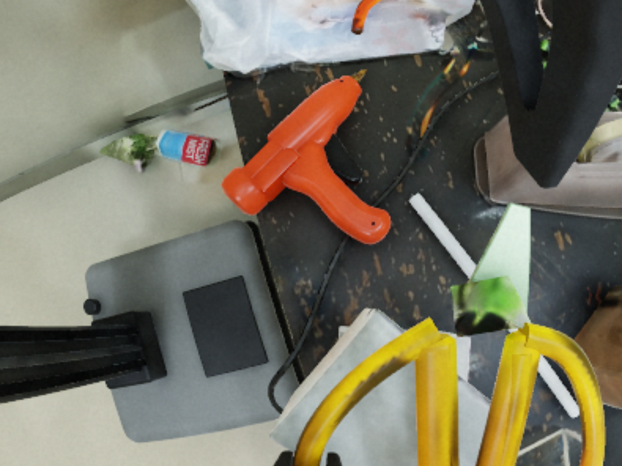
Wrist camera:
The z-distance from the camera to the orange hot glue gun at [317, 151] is 0.287 metres.
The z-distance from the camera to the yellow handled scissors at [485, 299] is 0.098 metres.
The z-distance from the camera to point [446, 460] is 0.098 metres.
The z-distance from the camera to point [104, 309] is 0.850 metres.
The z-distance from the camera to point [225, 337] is 0.811 metres.
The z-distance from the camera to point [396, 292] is 0.290 metres.
